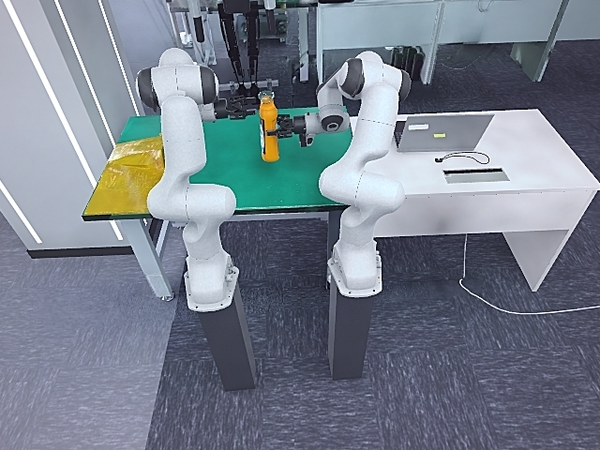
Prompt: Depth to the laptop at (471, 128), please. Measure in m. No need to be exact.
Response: 1.8m

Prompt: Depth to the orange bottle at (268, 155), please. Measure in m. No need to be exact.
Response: 1.8m

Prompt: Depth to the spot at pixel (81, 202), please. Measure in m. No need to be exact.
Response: 2.3m

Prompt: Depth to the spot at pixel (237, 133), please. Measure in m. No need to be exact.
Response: 2.2m

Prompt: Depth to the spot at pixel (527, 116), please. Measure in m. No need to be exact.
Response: 2.2m

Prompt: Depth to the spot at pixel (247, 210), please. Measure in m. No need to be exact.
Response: 1.8m

